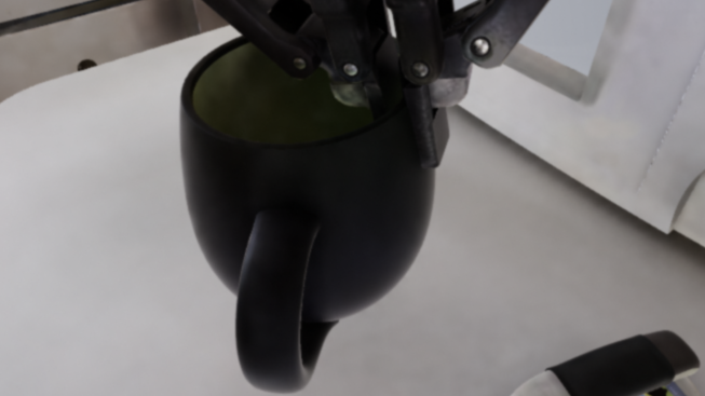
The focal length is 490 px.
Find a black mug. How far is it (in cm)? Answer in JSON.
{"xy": [329, 236], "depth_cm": 16.0}
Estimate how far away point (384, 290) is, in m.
0.191
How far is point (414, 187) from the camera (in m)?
0.170
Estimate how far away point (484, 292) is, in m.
0.311
